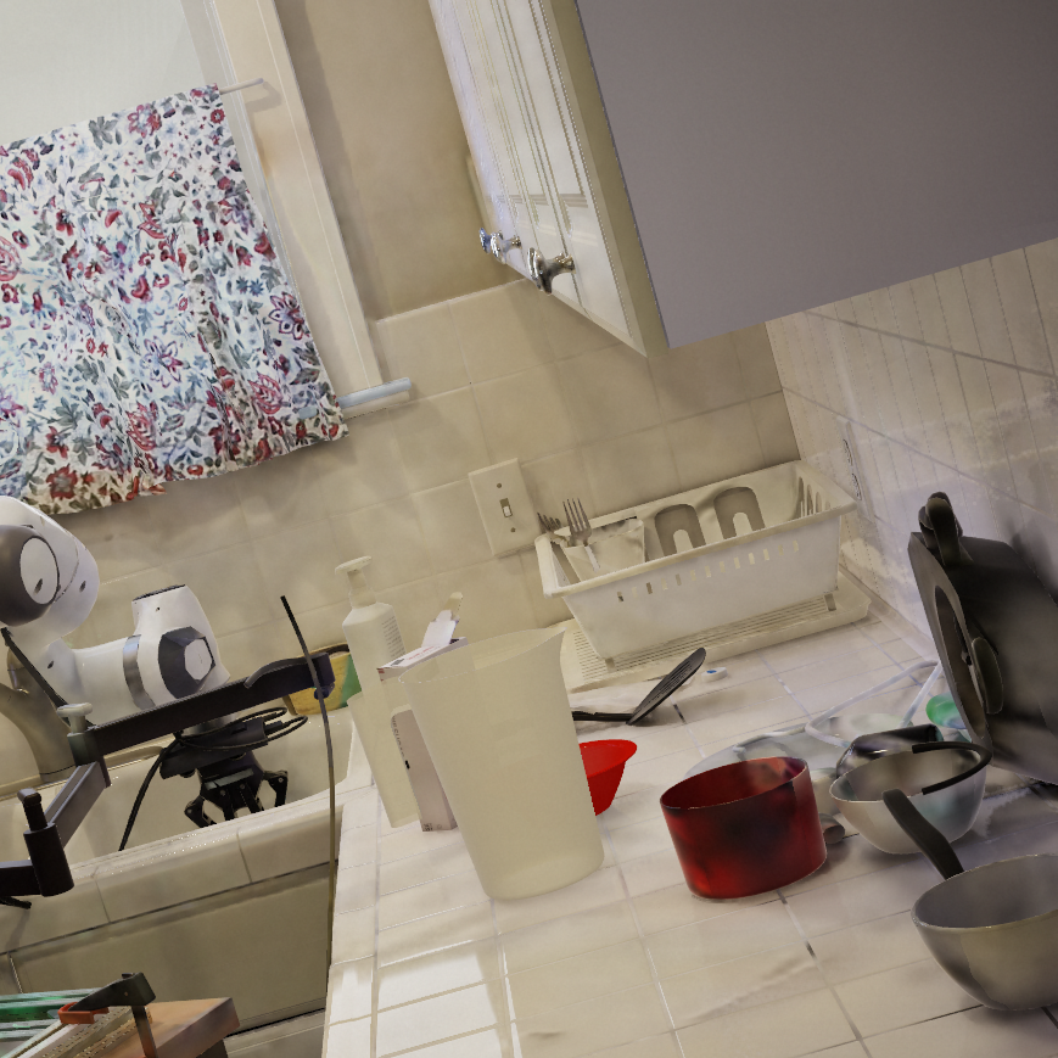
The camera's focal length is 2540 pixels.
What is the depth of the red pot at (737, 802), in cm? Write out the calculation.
True span: about 11.5 cm
Edges: (674, 846), (818, 810)
Span in pixels = sqrt((818 - 674)^2 + (846 - 810)^2) = 148 px
Distance = focal length * true span / span in pixels = 2540 * 11.5 / 148 = 197.4 cm
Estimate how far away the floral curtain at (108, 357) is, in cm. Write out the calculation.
True span: about 46.5 cm
Edges: (42, 132), (149, 495)
Span in pixels = sqrt((149 - 42)^2 + (495 - 132)^2) = 378 px
Distance = focal length * true span / span in pixels = 2540 * 46.5 / 378 = 312.5 cm
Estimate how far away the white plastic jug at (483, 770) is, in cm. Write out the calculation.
True span: about 22.6 cm
Edges: (453, 650), (515, 899)
Span in pixels = sqrt((515 - 453)^2 + (899 - 650)^2) = 257 px
Distance = focal length * true span / span in pixels = 2540 * 22.6 / 257 = 223.4 cm
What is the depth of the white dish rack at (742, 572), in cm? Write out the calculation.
True span: about 31.7 cm
Edges: (566, 605), (839, 528)
Span in pixels = sqrt((839 - 566)^2 + (605 - 528)^2) = 284 px
Distance = focal length * true span / span in pixels = 2540 * 31.7 / 284 = 283.5 cm
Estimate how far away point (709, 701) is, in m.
2.67
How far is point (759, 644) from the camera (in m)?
2.85
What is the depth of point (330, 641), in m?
3.29
